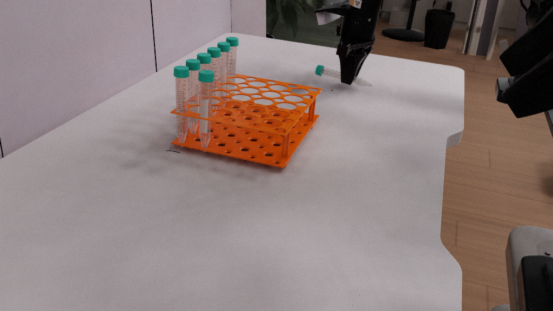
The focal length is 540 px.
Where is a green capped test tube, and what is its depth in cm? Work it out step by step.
Position in the image: (207, 92)
Opposite edges: (206, 82), (206, 118)
Apparent size = 118 − 82 = 36 px
Physical size ≈ 5.1 cm
Distance = focal length × physical size / apparent size = 540 × 5.1 / 36 = 76.5 cm
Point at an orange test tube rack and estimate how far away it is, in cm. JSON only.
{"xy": [281, 151], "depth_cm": 75.2}
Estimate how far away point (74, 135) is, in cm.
78.9
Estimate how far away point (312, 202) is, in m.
0.668
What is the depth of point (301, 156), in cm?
78.2
